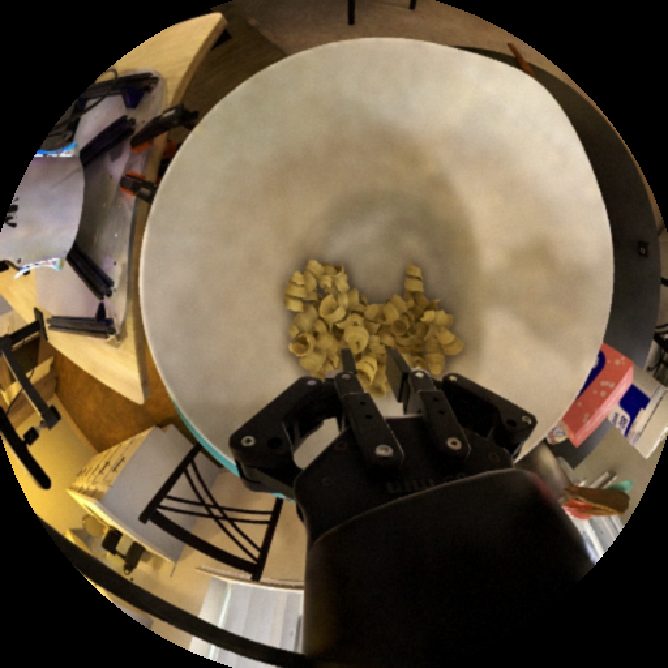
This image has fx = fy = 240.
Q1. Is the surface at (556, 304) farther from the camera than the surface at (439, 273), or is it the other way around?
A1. surface at (439, 273)

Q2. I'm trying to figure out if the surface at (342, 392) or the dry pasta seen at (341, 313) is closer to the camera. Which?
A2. surface at (342, 392)

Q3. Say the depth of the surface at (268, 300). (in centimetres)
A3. 20.5

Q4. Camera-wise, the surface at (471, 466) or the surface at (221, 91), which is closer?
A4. surface at (471, 466)

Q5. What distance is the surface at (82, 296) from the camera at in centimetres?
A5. 24.5

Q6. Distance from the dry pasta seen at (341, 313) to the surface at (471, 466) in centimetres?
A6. 17.2

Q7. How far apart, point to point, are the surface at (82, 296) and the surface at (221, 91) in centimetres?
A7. 121.1

